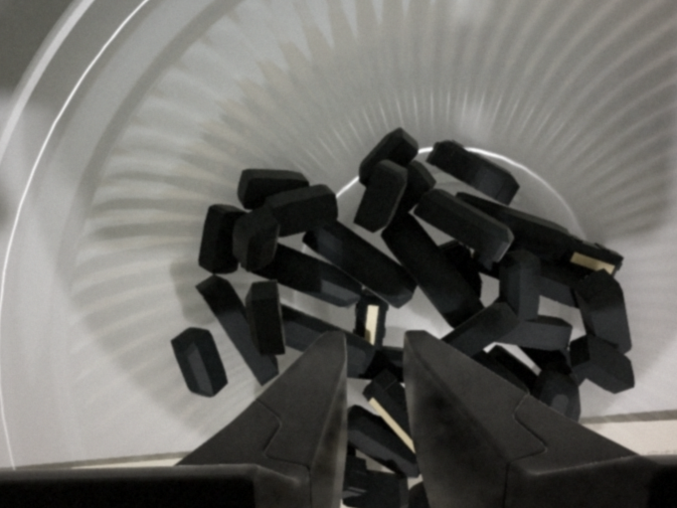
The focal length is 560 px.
Tell me the distance between the camera and the black toy brick near (342, 273).
13.3 cm.

Is it the spot at (264, 184) or the spot at (242, 437) that's closer to the camera?
The spot at (242, 437).

depth from camera for the spot at (452, 267)
12.9 cm.

